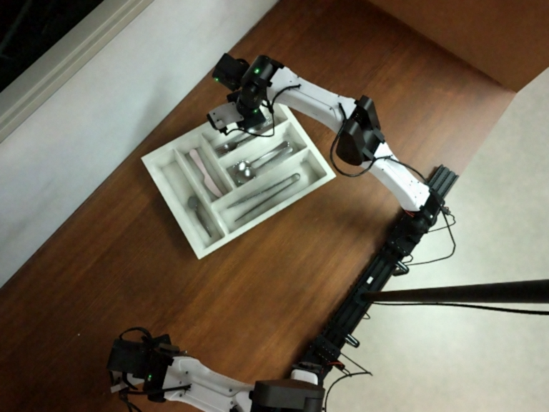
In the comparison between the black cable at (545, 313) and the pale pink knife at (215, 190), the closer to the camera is the black cable.
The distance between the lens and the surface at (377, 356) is one hundred sixty-five centimetres.
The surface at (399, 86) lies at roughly one hundred sixteen centimetres from the camera.
